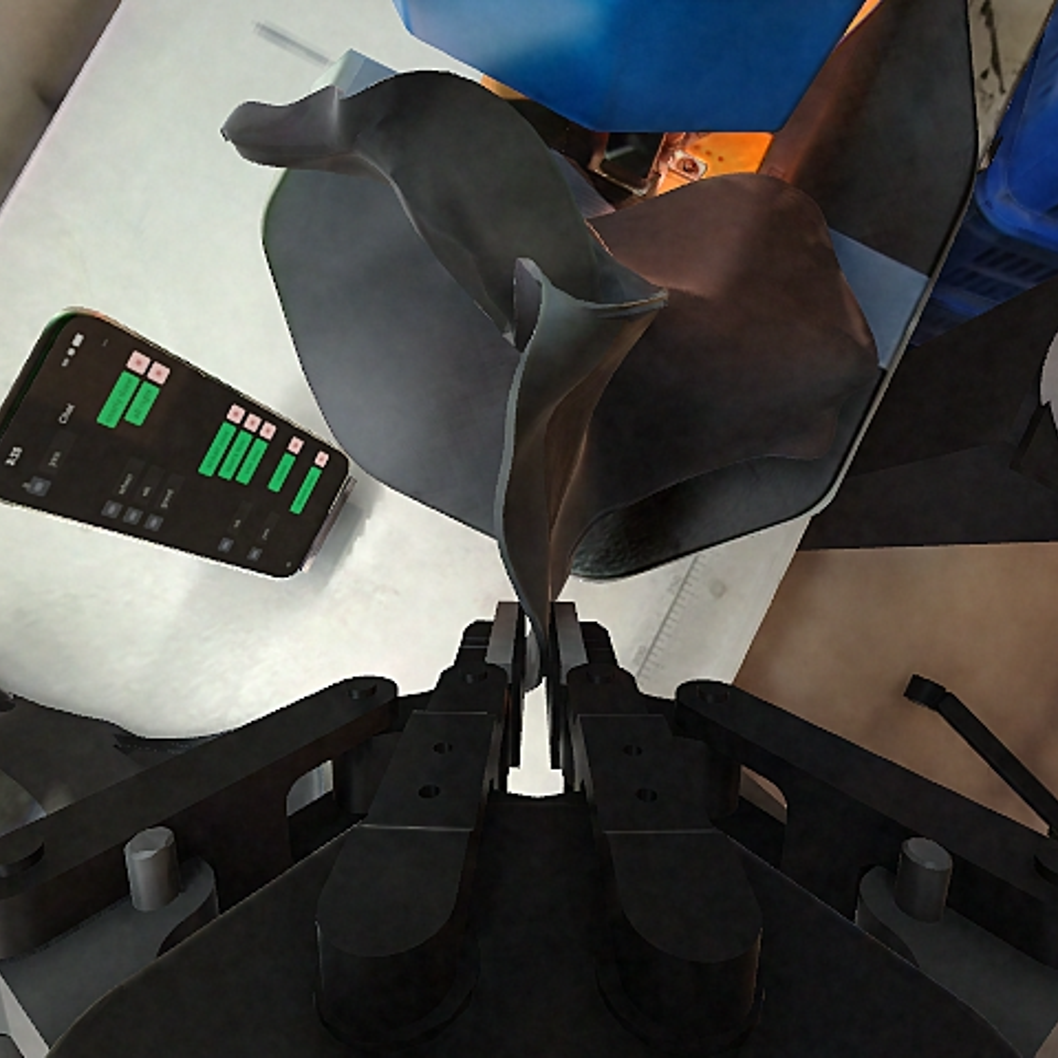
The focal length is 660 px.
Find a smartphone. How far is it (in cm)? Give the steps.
Pixel: (164, 486)
Edges: (11, 387), (310, 547)
Span in pixels = √((310 - 11)² + (547 - 387)²) = 339 px
True span ≈ 15.5 cm
Depth = focal length × true span / span in pixels = 660 × 15.5 / 339 = 30.2 cm
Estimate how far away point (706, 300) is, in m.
0.200
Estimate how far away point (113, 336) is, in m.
0.256
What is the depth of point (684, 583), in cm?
41.9
